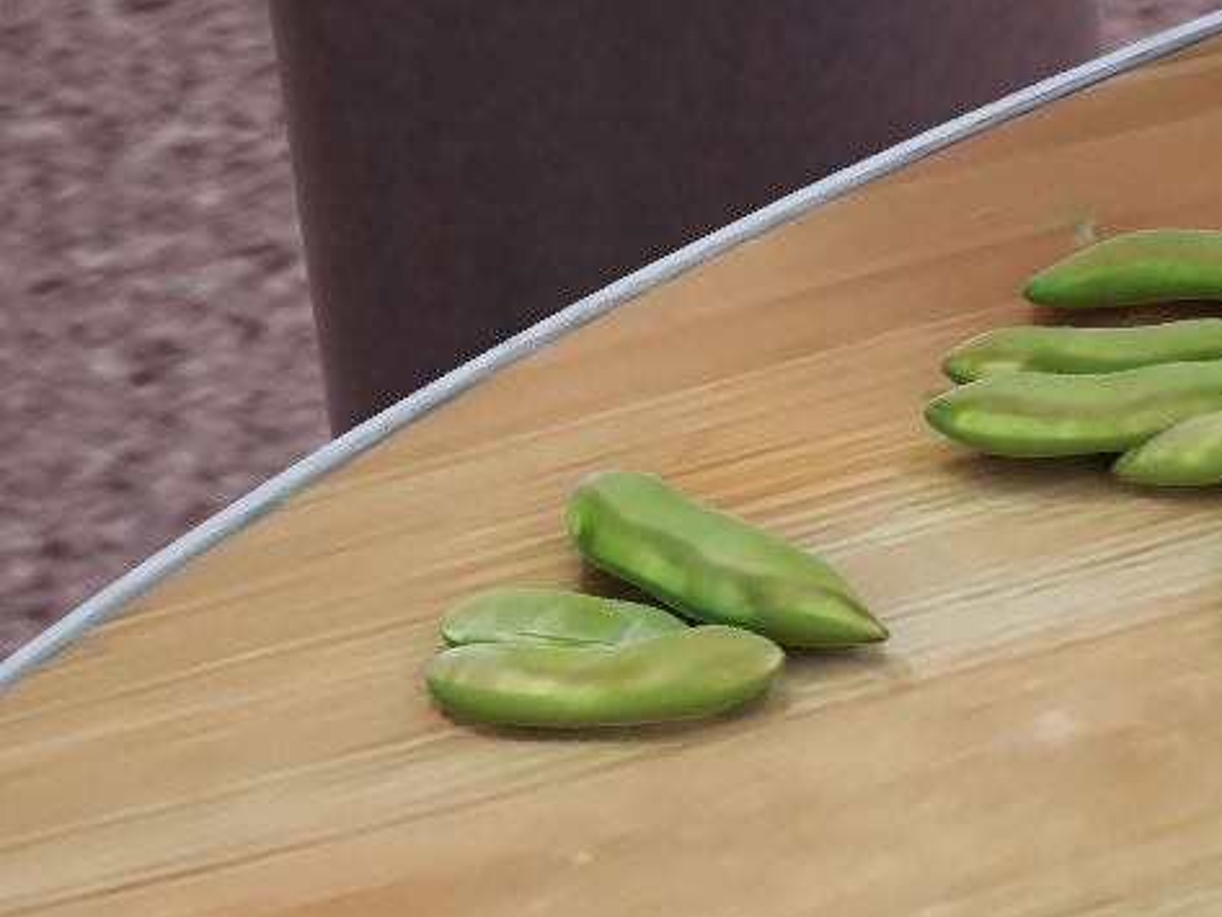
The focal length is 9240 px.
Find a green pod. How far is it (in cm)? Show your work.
Pixel: (670, 667)
Edges: (437, 657), (784, 657)
Size in pixels = 784 - 437 = 347 px
Real size ≈ 4.6 cm
Depth = focal length × real size / size in pixels = 9240 × 4.6 / 347 = 122.5 cm
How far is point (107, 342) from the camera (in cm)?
280.1
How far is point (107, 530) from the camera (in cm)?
270.7
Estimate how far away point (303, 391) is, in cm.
276.7
